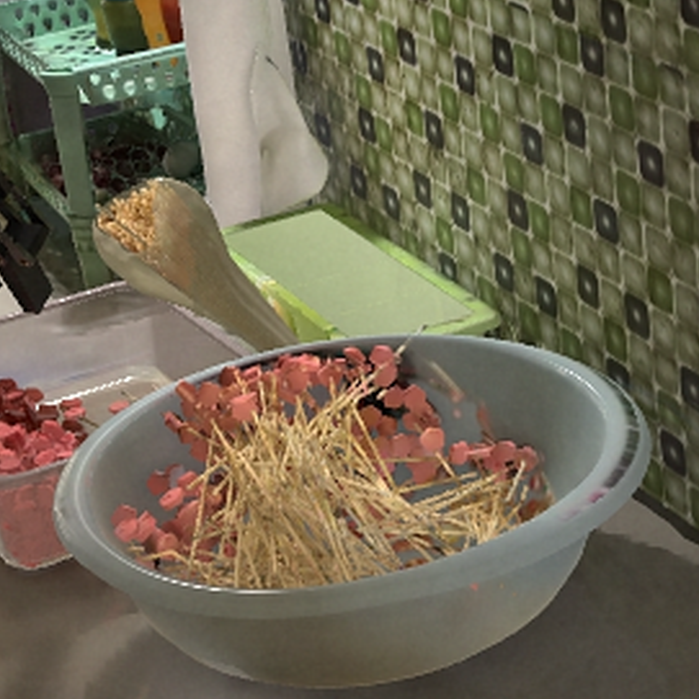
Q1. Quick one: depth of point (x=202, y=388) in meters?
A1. About 1.45 metres from the camera.

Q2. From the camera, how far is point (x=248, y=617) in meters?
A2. It's roughly 1.22 metres from the lens.

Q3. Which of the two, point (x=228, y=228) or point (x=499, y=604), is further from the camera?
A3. Point (x=228, y=228) is the more distant one.

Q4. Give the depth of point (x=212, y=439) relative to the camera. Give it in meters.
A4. Close to 1.44 metres.

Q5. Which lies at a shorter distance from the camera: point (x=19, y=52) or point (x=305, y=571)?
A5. The nearer one is point (x=305, y=571).

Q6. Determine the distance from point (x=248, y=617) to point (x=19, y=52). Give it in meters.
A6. Roughly 0.91 metres in a straight line.

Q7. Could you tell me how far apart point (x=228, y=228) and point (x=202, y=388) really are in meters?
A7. Looks like 0.40 metres.

